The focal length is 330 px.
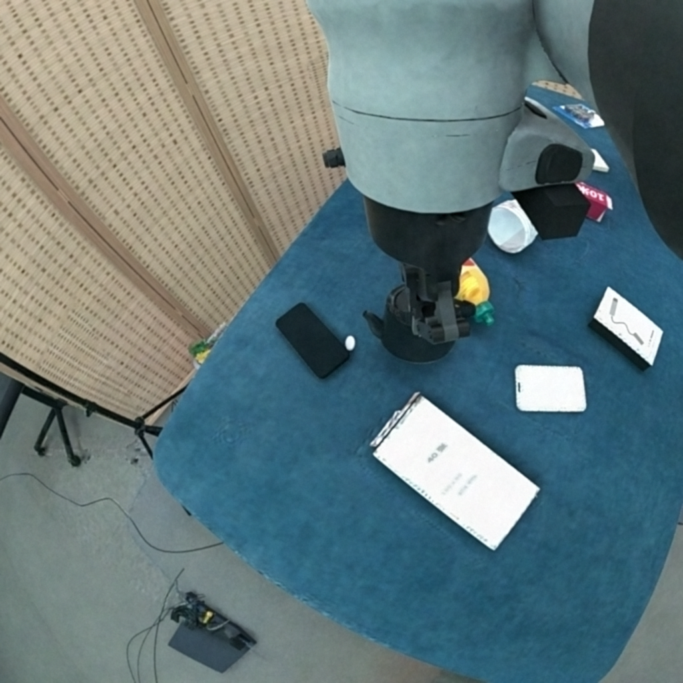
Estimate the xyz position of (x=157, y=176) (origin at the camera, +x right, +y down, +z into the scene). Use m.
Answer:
(-0.546, -0.489, 0.797)

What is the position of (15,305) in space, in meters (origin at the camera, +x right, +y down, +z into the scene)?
(-0.863, -0.094, 0.573)

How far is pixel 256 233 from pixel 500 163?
50.20 inches

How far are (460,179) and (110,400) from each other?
1284 millimetres

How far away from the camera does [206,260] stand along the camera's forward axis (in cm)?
112.4

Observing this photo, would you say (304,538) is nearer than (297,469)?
Yes

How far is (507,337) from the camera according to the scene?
394 mm

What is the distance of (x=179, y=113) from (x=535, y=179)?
1026 mm

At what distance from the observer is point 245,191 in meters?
1.113

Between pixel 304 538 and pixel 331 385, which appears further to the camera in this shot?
pixel 331 385

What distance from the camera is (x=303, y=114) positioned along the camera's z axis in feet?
3.315

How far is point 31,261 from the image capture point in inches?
22.49

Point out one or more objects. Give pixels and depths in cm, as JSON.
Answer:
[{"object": "black phone", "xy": [321, 360], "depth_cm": 41.6}, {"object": "small white box", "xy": [611, 319], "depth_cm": 34.6}, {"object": "flat white box", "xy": [471, 483], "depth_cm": 30.9}, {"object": "black tripod", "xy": [141, 431], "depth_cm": 83.5}]

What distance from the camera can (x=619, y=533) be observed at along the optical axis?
0.250 metres

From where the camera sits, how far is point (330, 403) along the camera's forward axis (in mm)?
399

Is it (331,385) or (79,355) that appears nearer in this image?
(331,385)

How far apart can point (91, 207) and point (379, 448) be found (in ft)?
3.013

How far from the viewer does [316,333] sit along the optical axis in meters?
0.435
